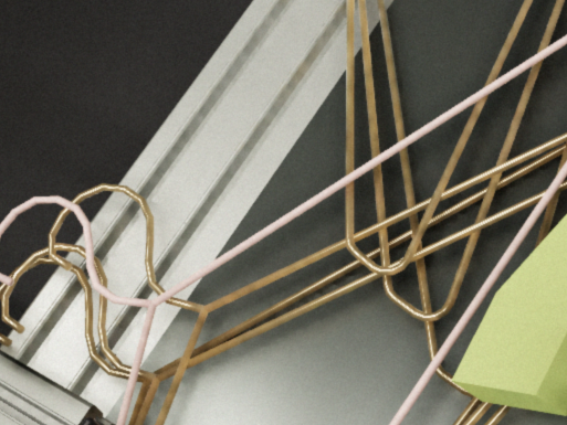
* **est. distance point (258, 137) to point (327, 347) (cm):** 11.6
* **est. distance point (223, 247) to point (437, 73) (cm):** 11.5
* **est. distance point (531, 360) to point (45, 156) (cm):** 59.3
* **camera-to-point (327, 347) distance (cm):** 51.8
